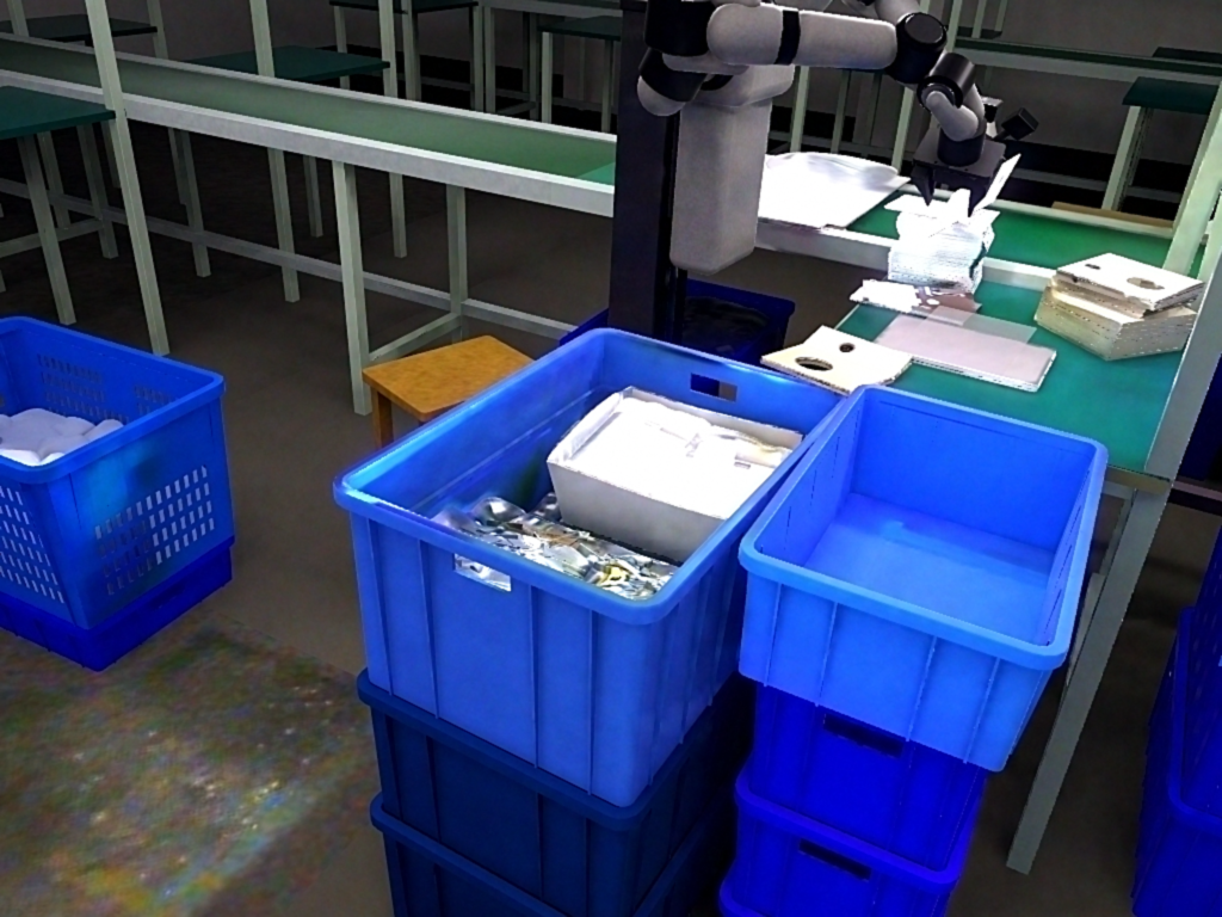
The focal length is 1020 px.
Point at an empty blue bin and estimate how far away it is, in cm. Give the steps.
Position in the image: (948, 650)
Edge pixels: (749, 530), (1076, 613)
Size in the image = sqrt((1076 - 749)^2 + (613 - 530)^2) = 337 px
Physical size: about 33.2 cm
Depth = focal length * physical size / size in the image = 1020 * 33.2 / 337 = 100.5 cm
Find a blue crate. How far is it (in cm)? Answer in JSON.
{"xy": [84, 503], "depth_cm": 182.6}
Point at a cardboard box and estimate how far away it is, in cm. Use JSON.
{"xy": [588, 499], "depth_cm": 142.9}
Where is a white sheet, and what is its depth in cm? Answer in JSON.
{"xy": [809, 195], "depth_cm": 231.2}
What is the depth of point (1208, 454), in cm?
282.3
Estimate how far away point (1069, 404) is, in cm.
148.9
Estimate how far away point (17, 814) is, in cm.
169.8
